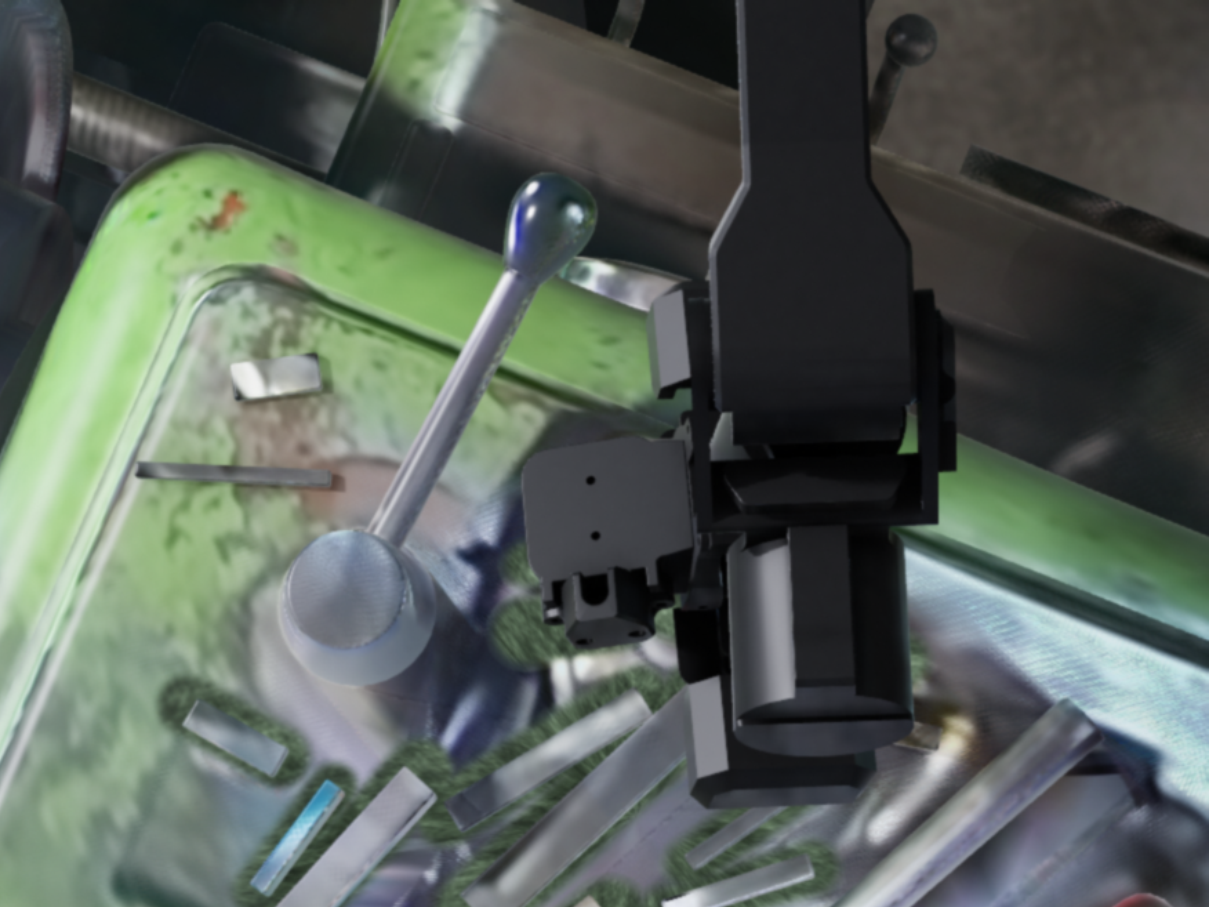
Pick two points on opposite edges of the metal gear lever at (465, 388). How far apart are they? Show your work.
Physical size ≈ 20.3 cm
Edge pixels: (321, 677), (571, 178)
Size in pixels = sqrt((571 - 321)^2 + (677 - 178)^2) = 558 px
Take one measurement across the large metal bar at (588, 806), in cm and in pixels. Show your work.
Physical size ≈ 2.0 cm
Edge pixels: (572, 788), (609, 828)
Size in pixels = sqrt((609 - 572)^2 + (828 - 788)^2) = 54 px
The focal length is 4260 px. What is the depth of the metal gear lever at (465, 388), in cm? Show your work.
Distance = focal length * physical size / size in pixels = 4260 * 20.3 / 558 = 155.0 cm
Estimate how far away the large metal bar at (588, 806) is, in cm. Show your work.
Distance = focal length * physical size / size in pixels = 4260 * 2.0 / 54 = 157.8 cm
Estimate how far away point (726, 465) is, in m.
1.333
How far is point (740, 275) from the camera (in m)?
1.293
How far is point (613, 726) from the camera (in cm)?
156.6
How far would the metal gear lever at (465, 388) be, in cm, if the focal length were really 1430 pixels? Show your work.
Distance = focal length * physical size / size in pixels = 1430 * 20.3 / 558 = 52.0 cm
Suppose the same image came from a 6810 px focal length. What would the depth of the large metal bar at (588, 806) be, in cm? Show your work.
Distance = focal length * physical size / size in pixels = 6810 * 2.0 / 54 = 252.2 cm
